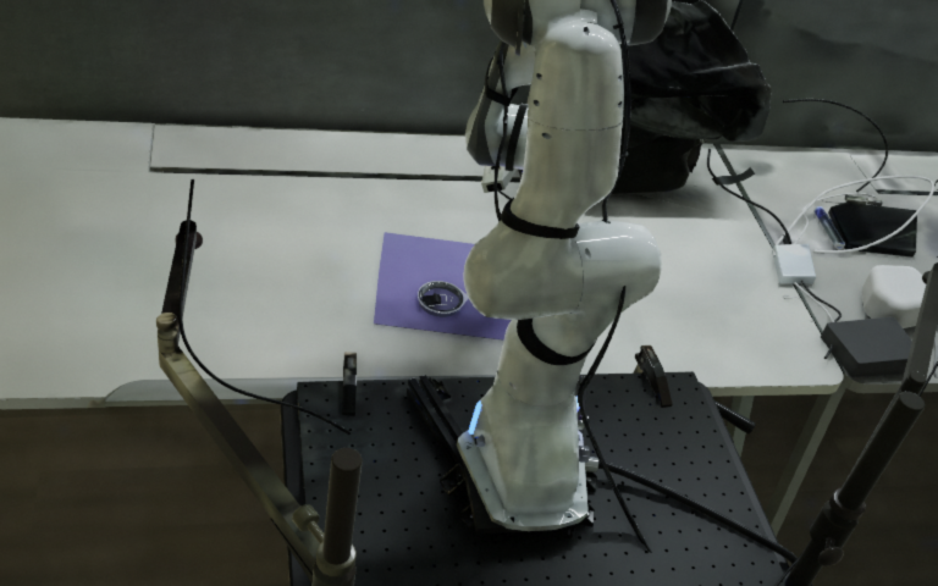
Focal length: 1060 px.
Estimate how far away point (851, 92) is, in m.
2.450
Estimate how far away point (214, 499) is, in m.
2.398
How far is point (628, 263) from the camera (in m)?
1.282
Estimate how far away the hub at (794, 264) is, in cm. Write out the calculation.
Actual size ≈ 8.0 cm
Endpoints: (774, 264), (813, 264)
Apparent size = 813 - 774 = 39 px
Distance = focal length * actual size / apparent size = 1060 * 8.0 / 39 = 217.4 cm
